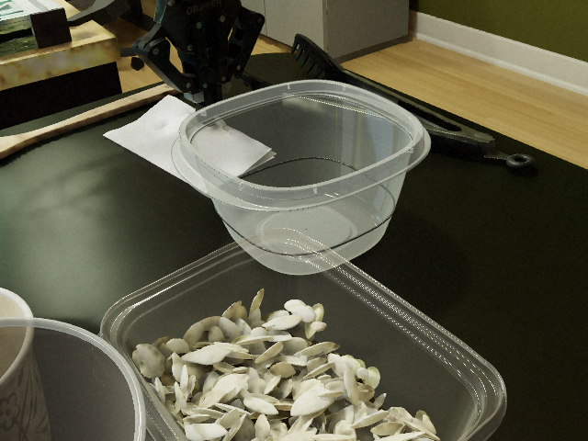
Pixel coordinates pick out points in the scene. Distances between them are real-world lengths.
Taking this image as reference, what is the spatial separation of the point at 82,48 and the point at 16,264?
1.105 feet

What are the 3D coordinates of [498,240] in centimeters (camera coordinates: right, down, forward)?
(15.2, 1.5, 51.5)

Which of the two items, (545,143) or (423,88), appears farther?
(423,88)

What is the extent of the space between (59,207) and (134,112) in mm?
187

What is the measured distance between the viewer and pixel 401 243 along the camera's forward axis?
517mm

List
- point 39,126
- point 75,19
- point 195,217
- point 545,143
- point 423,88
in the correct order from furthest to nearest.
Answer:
point 423,88 → point 545,143 → point 75,19 → point 39,126 → point 195,217

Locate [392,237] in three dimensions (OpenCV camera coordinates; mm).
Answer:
(75, 13, 525)

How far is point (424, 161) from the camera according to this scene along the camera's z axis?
0.62 meters

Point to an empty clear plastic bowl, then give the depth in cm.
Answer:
(275, 151), 56.7 cm

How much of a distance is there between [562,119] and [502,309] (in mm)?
2015

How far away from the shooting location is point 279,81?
791mm

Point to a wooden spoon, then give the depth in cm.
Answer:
(129, 102), 73.7 cm

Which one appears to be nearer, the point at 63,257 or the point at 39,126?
the point at 63,257

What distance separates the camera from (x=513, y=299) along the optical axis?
0.46m

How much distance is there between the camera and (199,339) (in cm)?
40.0

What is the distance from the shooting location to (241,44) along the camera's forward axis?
652mm

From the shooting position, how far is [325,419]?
35.6cm

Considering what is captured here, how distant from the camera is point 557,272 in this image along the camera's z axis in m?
0.48

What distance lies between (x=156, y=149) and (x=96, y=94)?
8.57 inches
